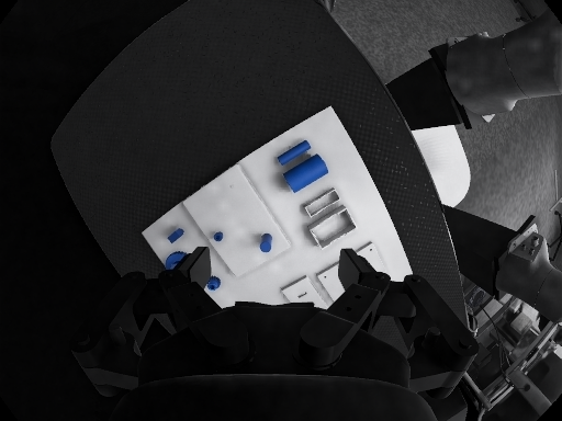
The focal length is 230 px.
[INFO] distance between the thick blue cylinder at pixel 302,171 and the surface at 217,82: 7.7 inches
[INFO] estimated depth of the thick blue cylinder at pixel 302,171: 12.4 inches
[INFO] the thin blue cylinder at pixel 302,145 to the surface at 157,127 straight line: 9.4 inches
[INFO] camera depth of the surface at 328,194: 13.9 inches
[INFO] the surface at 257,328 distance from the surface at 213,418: 2.1 inches
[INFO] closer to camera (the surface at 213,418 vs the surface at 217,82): the surface at 213,418
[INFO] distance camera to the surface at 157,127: 13.0 inches
